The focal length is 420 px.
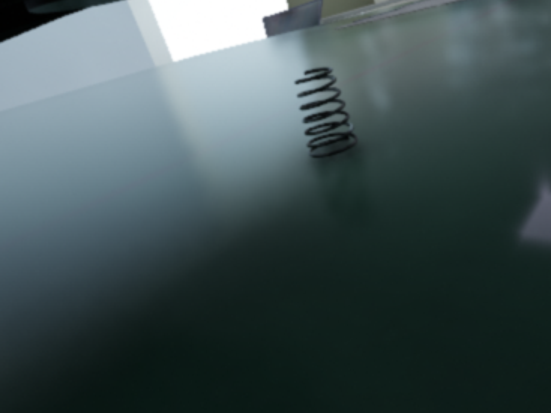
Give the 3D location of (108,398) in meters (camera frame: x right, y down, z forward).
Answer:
(-0.025, 0.030, 0.072)

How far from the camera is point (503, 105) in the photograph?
0.453ft

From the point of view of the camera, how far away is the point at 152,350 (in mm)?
80

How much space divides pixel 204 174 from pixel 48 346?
0.298 ft

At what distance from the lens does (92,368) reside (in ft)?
0.27

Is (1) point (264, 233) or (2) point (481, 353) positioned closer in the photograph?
(2) point (481, 353)

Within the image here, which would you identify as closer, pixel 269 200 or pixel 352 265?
pixel 352 265

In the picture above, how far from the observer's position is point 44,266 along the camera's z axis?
13.6 cm

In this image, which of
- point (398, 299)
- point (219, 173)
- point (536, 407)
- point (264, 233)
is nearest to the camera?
point (536, 407)

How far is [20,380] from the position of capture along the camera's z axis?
0.282 feet

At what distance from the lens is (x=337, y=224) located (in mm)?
99

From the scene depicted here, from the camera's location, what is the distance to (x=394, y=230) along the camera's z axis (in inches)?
3.45

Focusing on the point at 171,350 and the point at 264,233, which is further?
the point at 264,233

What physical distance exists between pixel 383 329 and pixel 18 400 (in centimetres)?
6.3

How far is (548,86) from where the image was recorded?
0.14 m

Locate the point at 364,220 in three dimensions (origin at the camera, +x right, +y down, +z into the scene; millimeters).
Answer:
(21, 3, 96)

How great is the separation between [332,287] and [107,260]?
72mm

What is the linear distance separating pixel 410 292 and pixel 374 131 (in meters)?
0.10

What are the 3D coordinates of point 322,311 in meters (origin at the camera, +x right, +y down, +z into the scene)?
(0.008, 0.018, 0.072)

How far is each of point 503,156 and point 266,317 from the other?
74 mm

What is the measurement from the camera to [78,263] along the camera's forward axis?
0.424ft

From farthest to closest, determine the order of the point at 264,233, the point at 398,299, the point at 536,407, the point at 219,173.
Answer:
the point at 219,173 > the point at 264,233 > the point at 398,299 > the point at 536,407

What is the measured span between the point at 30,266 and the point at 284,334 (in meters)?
0.10
